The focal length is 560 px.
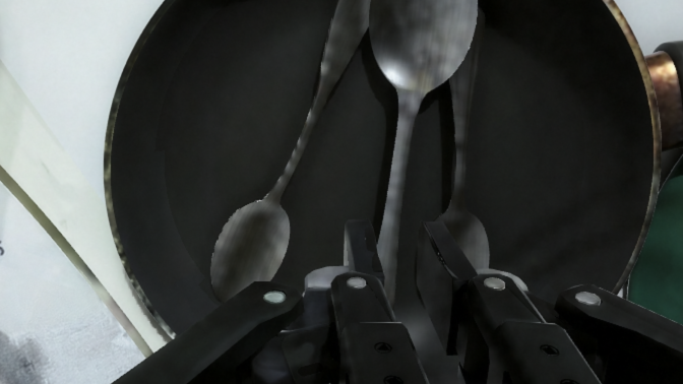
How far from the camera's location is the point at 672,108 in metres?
0.204

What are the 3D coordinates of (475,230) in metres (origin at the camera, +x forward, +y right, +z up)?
(0.245, 0.057, -0.016)

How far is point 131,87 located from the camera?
0.194m

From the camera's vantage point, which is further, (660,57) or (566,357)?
(660,57)

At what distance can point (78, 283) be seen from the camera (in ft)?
0.734

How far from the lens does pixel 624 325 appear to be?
0.114 m

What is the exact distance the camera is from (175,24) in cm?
19.2

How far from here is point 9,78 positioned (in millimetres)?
222

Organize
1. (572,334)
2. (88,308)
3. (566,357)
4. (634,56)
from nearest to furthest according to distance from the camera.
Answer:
(566,357), (572,334), (634,56), (88,308)

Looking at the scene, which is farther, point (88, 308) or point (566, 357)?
point (88, 308)

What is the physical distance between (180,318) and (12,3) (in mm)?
144

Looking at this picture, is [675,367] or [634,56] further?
[634,56]

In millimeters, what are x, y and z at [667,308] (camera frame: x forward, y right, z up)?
(260, 145, -52)

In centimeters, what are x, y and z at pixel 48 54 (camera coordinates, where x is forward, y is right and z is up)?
(22.1, -12.1, 5.7)

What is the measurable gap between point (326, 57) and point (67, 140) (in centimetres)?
11.9

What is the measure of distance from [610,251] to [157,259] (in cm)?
18.1

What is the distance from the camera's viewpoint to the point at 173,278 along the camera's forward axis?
231mm

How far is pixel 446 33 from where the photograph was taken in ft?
0.680

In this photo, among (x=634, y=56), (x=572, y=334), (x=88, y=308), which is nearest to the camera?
(x=572, y=334)

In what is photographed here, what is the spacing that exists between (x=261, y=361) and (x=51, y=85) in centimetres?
17.1

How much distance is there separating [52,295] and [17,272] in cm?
1.6

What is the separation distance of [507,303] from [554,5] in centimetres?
13.0

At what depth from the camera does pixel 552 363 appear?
0.305 feet
